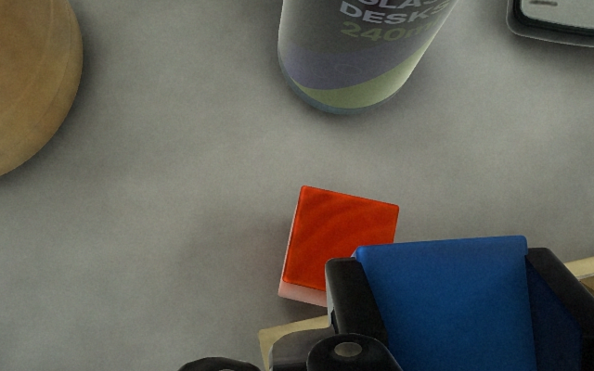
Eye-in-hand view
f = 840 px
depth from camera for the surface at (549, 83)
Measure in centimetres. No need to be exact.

About 32 cm.

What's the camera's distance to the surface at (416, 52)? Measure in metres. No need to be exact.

About 0.26 m.

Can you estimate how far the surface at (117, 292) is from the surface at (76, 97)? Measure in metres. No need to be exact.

About 0.07 m.

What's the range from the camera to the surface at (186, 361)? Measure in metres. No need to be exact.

About 0.29 m.

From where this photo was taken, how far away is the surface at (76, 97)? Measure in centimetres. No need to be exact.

About 31 cm.

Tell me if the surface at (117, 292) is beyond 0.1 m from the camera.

Yes.

